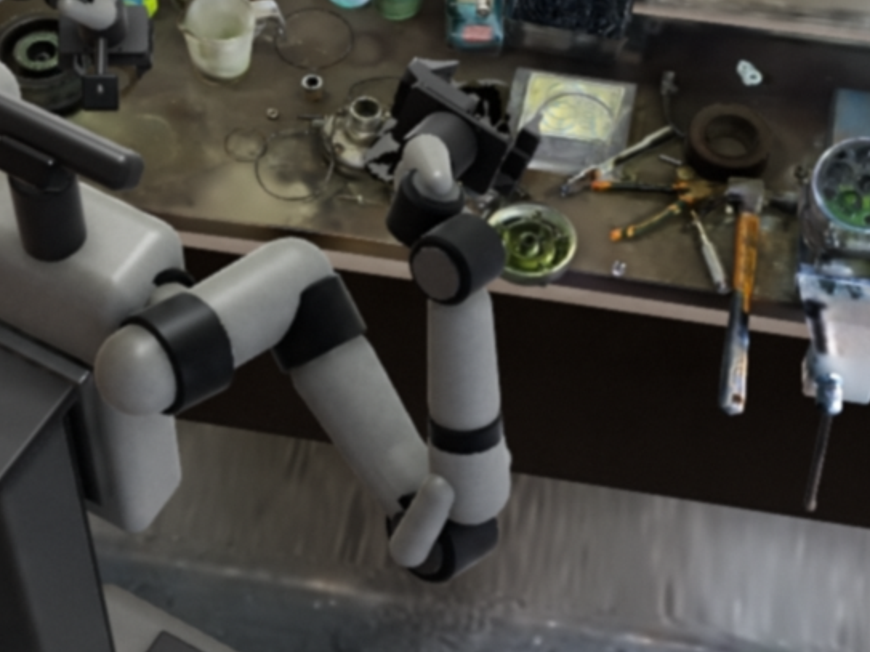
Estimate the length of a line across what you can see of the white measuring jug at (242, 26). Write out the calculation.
Physical size: about 12.0 cm
Edges: (189, 48), (280, 12)
Size in the image = sqrt((280 - 189)^2 + (48 - 12)^2) = 98 px
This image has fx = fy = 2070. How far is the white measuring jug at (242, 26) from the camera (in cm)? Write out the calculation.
Distance from the camera = focal length * physical size / size in the image = 2070 * 12.0 / 98 = 253.5 cm
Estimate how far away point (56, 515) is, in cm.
199.6
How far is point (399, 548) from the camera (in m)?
1.838
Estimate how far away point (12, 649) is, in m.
2.157
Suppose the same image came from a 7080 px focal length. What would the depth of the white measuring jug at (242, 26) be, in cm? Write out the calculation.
Distance from the camera = focal length * physical size / size in the image = 7080 * 12.0 / 98 = 866.9 cm
